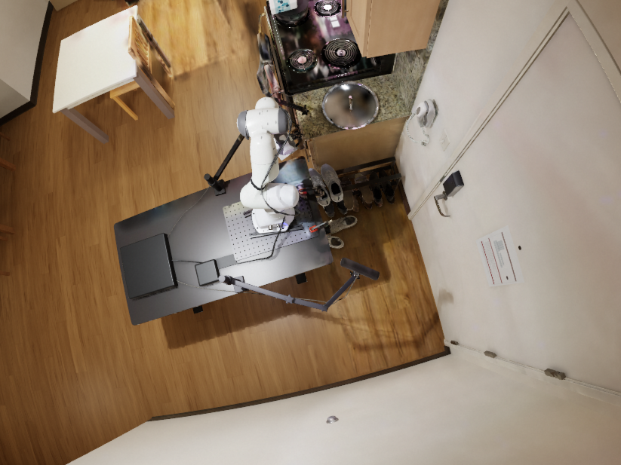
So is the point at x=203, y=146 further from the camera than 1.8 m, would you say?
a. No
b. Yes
b
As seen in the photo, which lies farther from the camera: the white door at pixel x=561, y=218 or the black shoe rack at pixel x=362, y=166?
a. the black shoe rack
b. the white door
a
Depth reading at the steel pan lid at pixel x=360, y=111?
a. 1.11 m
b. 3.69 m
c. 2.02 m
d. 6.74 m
c
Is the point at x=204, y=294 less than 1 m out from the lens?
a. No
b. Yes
a
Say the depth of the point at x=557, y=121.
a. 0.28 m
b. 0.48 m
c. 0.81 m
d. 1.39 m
c
